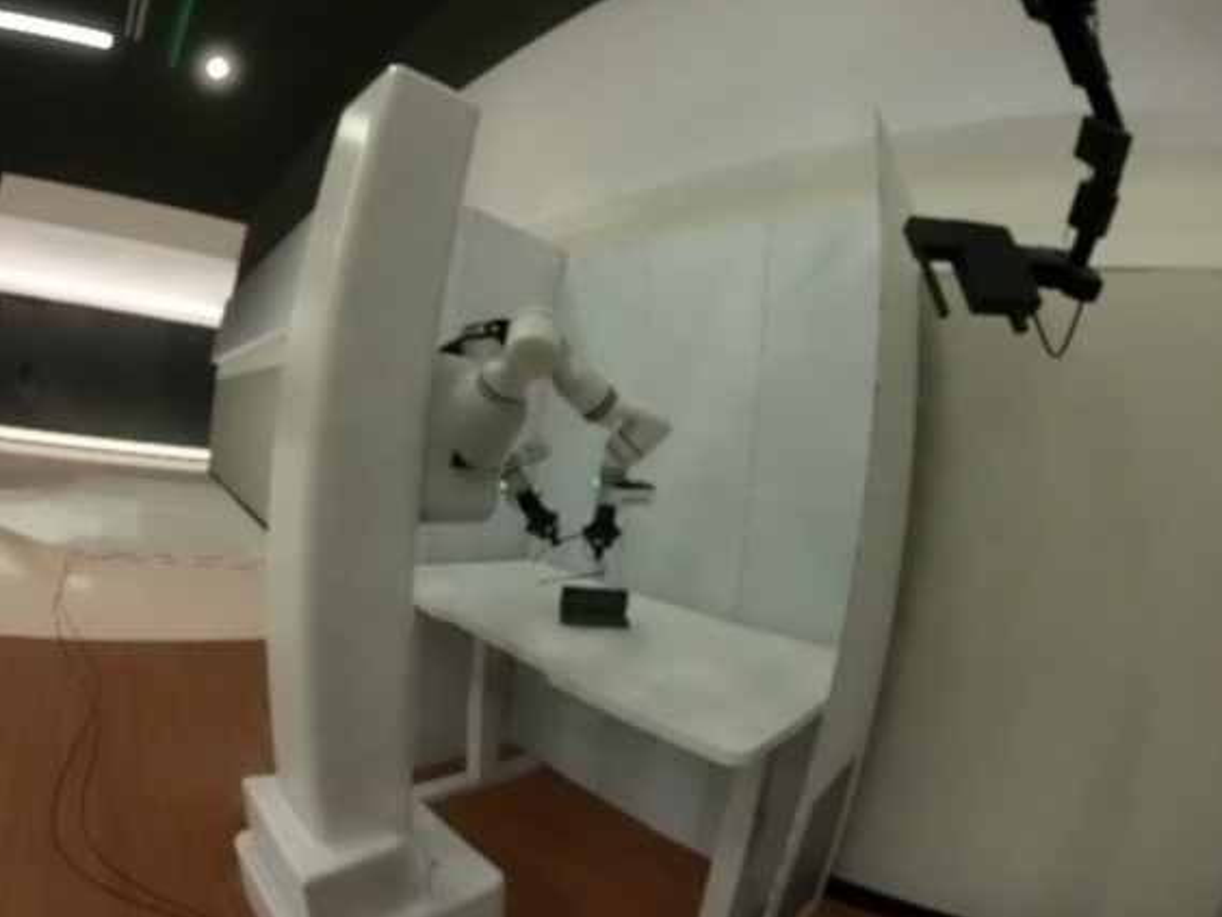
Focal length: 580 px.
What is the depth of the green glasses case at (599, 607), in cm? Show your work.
Actual size ≈ 16.4 cm
Opposite edges: (559, 605), (627, 609)
Size in pixels = √((627 − 559)² + (609 − 605)²) = 68 px
Distance from the camera = focal length × actual size ÷ size in pixels = 580 × 16.4 ÷ 68 = 139.9 cm
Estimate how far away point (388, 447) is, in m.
0.819
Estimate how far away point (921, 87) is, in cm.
107.5
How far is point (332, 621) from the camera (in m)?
0.746
